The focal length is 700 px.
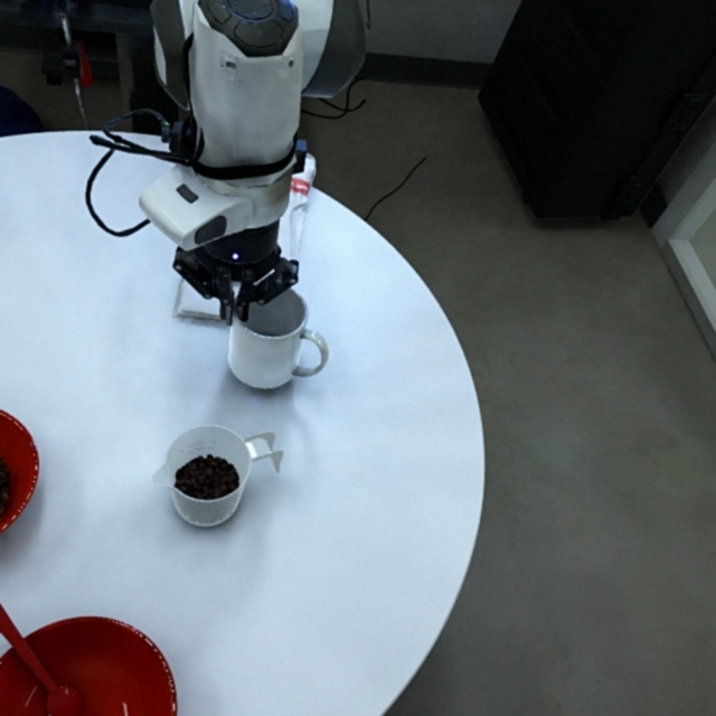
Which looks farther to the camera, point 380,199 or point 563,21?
point 380,199

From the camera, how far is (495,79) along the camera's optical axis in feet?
7.55

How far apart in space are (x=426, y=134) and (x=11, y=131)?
127.9cm

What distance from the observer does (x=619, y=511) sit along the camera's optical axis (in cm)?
168.0

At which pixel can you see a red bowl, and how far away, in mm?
(19, 451), 705 mm

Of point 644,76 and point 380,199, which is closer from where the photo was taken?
point 644,76

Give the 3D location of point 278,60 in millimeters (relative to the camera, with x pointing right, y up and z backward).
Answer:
(-57, 210, -496)

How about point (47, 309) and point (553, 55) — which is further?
point (553, 55)

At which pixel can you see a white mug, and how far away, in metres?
(281, 339), 0.742 metres

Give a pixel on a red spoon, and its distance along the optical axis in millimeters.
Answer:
[73, 703], 604 millimeters

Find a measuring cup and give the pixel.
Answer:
(224, 439)

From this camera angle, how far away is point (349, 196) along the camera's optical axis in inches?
84.17

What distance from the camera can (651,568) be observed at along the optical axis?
1.61 m

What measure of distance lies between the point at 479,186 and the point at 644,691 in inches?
59.59

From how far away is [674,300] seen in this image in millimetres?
2139

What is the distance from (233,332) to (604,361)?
1.44 metres

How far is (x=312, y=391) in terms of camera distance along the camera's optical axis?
849mm

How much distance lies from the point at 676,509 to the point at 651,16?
116.7 cm

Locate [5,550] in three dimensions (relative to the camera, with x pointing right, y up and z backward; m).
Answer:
(-0.342, -0.187, -0.679)

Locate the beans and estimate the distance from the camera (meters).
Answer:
[194,474], 0.721 meters

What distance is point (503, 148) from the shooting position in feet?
7.48

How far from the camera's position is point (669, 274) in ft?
7.23
